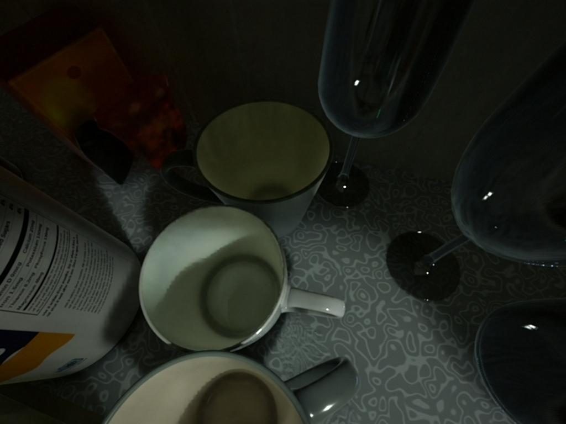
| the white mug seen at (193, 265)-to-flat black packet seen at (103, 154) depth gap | 4.2 cm |
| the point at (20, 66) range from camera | 20.3 cm |
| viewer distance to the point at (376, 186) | 28.5 cm |
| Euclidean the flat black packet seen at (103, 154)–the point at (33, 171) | 13.4 cm |
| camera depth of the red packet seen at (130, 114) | 21.3 cm |
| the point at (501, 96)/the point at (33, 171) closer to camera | the point at (501, 96) |
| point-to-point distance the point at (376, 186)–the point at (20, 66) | 32.7 cm |
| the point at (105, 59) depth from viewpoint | 24.2 cm |
